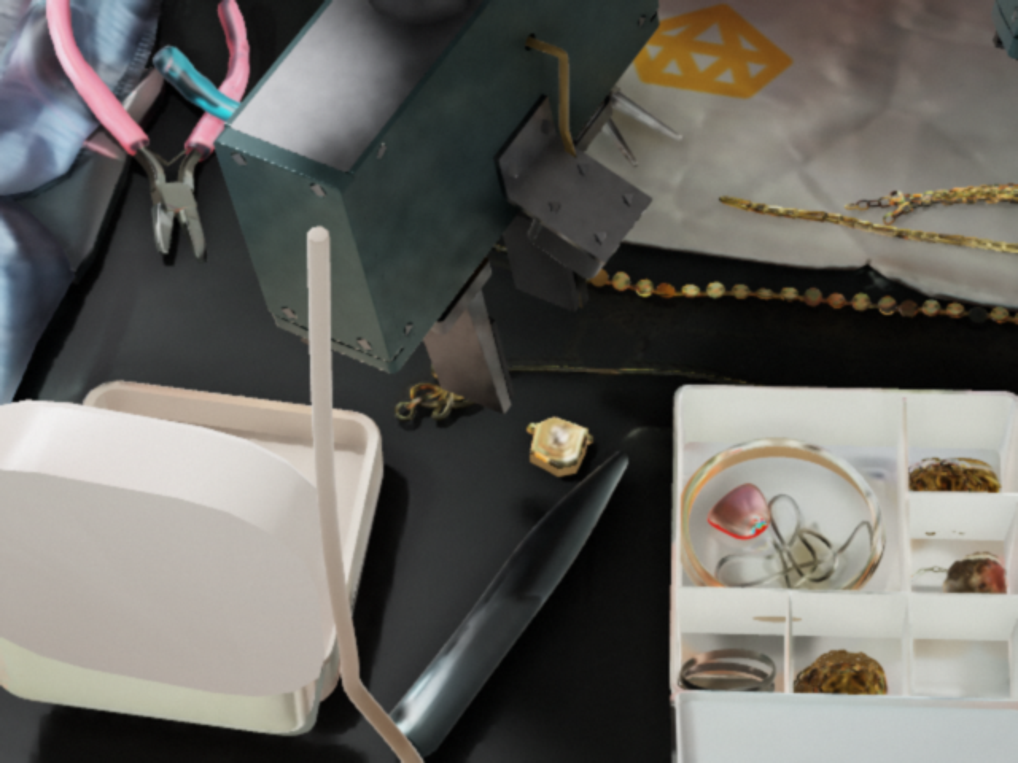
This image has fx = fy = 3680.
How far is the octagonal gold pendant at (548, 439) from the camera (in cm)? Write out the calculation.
True span: about 2.2 cm
Endpoints: (526, 428), (583, 458)
Span in the image = sqrt((583 - 526)^2 + (458 - 428)^2) = 64 px
Depth = focal length * true span / span in the image = 3680 * 2.2 / 64 = 126.5 cm
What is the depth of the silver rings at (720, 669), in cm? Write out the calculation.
True span: about 3.0 cm
Endpoints: (681, 668), (776, 671)
Span in the image = sqrt((776 - 681)^2 + (671 - 668)^2) = 95 px
Depth = focal length * true span / span in the image = 3680 * 3.0 / 95 = 116.2 cm
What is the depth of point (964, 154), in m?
1.264
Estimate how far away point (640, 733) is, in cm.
114.7
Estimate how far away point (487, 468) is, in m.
1.201
